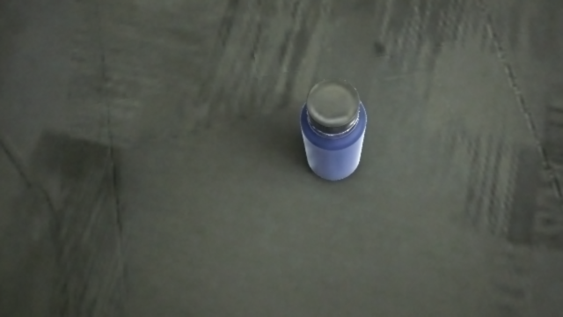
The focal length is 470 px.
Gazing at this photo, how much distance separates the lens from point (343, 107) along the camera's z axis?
0.588 meters

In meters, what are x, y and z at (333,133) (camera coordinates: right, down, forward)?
(0.067, -0.032, 0.603)

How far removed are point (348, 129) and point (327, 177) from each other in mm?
192

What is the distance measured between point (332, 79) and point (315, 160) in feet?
0.516

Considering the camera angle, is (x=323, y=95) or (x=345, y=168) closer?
(x=323, y=95)

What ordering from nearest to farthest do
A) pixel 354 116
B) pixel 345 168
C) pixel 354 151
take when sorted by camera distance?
pixel 354 116, pixel 354 151, pixel 345 168

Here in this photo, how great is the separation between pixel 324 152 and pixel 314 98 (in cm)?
9.0

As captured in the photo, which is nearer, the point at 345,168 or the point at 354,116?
the point at 354,116

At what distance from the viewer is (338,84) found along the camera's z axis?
597mm

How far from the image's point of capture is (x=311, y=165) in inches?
30.63

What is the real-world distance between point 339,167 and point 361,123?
11.1cm

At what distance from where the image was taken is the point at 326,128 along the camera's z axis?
58.8 cm

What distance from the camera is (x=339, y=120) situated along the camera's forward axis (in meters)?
0.584

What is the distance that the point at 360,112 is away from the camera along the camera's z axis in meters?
0.634

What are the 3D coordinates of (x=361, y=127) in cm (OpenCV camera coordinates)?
(10.7, -4.2, 63.1)

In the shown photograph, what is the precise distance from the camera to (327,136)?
2.013ft

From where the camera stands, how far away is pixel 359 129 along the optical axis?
62.9 cm
